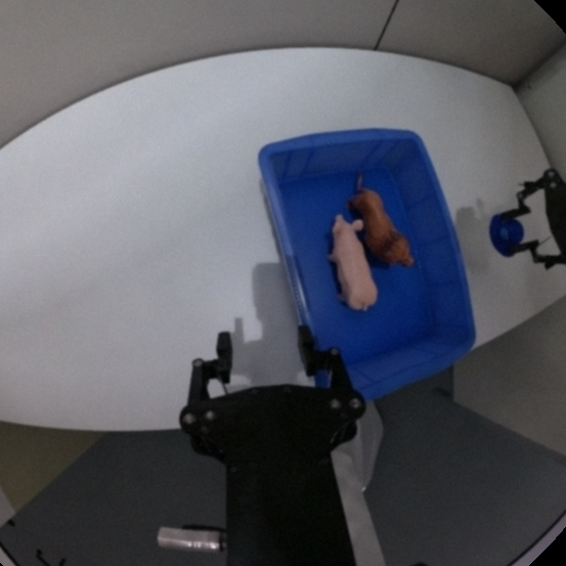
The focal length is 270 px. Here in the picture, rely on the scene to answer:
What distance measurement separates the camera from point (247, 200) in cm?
28.7

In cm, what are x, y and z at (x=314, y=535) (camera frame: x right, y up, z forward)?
(1.3, -8.8, 6.3)

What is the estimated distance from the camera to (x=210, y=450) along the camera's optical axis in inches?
4.38

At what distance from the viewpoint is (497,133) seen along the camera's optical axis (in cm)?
33.8

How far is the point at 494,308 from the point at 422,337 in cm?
14.9

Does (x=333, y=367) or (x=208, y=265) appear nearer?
(x=333, y=367)

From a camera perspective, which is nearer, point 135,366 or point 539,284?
point 135,366

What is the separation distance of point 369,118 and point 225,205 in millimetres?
235

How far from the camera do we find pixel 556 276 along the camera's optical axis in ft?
1.098

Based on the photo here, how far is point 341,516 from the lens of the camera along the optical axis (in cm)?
6.9

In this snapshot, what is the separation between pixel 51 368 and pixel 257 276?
1.017 ft

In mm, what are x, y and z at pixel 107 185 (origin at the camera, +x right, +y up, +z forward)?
(-220, 124, 272)

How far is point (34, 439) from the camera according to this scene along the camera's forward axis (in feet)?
1.387

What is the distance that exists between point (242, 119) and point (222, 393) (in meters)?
0.331

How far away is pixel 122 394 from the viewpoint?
260mm

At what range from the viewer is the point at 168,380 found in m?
0.267

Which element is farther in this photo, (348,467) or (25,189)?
(348,467)
